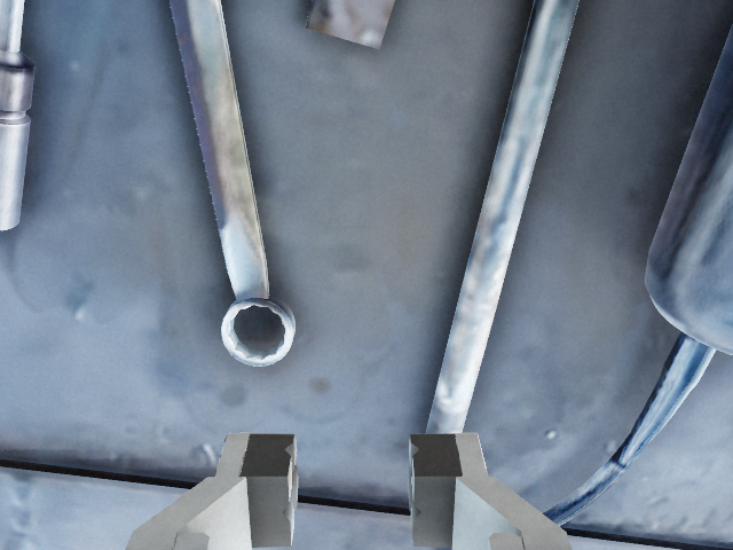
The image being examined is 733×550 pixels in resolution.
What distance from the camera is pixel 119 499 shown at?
0.907 feet

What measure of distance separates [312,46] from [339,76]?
0.012m

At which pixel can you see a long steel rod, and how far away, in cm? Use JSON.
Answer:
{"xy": [545, 65], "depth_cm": 21.0}

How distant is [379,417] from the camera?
27.4 centimetres

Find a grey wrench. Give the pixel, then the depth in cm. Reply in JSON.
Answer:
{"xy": [194, 18], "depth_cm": 21.0}

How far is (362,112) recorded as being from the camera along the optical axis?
0.748 feet

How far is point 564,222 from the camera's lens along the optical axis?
0.245m

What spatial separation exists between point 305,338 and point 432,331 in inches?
1.72

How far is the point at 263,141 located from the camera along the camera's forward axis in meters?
0.231

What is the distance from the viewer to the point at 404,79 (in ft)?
0.736

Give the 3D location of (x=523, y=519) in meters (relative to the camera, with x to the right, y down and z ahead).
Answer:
(0.028, 0.043, 0.135)

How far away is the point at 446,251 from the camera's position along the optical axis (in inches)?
9.75

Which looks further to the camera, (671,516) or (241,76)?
(671,516)

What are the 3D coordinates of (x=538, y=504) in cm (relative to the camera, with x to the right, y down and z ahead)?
(6.6, 8.8, 29.2)

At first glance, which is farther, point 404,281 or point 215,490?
point 404,281

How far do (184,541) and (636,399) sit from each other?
19.3cm

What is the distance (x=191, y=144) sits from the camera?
0.231 meters

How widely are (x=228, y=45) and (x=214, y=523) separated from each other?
13.7 cm

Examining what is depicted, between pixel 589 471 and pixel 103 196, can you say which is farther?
pixel 589 471
